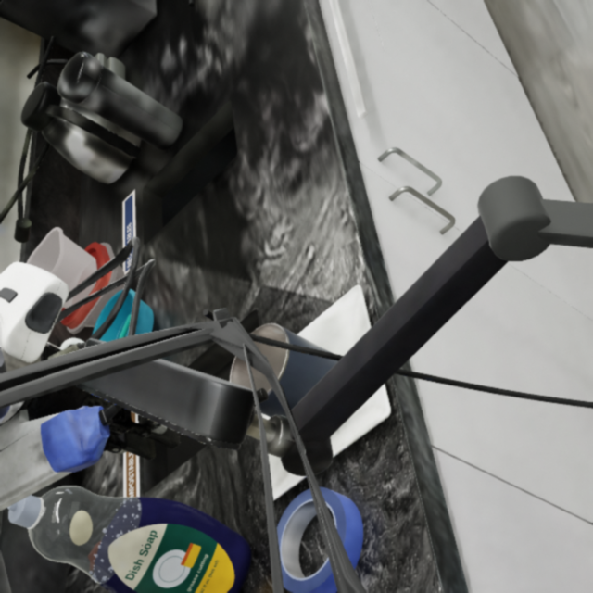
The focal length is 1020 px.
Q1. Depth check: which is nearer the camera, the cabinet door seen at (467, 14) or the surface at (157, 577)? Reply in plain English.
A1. Closer: the surface at (157, 577)

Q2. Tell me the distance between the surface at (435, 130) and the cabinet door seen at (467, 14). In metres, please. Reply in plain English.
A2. The distance is about 0.77 metres.

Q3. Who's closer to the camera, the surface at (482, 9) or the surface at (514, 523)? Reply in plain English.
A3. The surface at (514, 523) is the nearer one.

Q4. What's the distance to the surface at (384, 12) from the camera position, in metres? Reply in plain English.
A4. The surface at (384, 12) sits about 1.85 metres away.

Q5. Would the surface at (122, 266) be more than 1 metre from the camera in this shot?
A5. Yes

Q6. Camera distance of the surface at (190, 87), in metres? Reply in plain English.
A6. Roughly 1.73 metres from the viewpoint.

